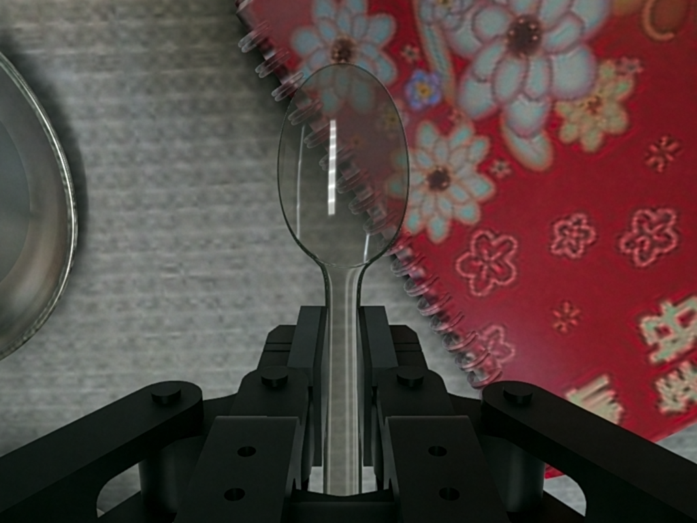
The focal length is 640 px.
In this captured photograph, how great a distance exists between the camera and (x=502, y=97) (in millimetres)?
202

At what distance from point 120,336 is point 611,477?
0.20 meters

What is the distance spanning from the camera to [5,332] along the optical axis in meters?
0.24

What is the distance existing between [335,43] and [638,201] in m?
0.11

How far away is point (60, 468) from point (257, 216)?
147 mm

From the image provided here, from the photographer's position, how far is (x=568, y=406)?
0.351ft

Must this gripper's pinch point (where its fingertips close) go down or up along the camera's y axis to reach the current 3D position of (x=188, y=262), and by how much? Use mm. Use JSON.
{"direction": "up", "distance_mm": 22}

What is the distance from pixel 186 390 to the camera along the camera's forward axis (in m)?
0.11

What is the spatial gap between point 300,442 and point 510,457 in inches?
1.41

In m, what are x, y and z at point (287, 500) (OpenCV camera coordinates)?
(-0.008, 0.030, 0.080)

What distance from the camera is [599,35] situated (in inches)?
7.68

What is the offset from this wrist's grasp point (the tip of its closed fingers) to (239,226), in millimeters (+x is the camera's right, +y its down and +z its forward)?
(-38, -35, 77)

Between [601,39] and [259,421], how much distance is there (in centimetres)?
16.4

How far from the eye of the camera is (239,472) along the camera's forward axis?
3.19 inches

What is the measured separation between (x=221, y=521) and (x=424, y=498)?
0.02 metres

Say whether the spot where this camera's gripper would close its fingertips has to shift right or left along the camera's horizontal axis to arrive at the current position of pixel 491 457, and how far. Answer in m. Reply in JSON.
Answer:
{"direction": "right", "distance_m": 0.026}

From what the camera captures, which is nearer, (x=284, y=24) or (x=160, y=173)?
(x=284, y=24)

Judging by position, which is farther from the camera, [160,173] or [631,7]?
[160,173]

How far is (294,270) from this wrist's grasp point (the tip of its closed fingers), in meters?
0.09

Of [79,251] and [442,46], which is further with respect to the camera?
[79,251]

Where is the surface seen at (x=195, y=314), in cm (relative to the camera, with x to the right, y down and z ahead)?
(-5.8, 2.0, 24.2)

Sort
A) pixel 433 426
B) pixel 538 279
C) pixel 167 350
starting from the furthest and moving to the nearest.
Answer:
pixel 167 350 → pixel 538 279 → pixel 433 426

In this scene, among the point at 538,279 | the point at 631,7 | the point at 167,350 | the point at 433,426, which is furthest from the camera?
the point at 167,350

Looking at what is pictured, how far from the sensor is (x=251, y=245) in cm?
23.4

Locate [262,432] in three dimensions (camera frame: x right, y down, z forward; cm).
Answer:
(-1.2, 2.4, 9.0)

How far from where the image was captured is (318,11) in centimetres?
19.6

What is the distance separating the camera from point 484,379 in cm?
24.2
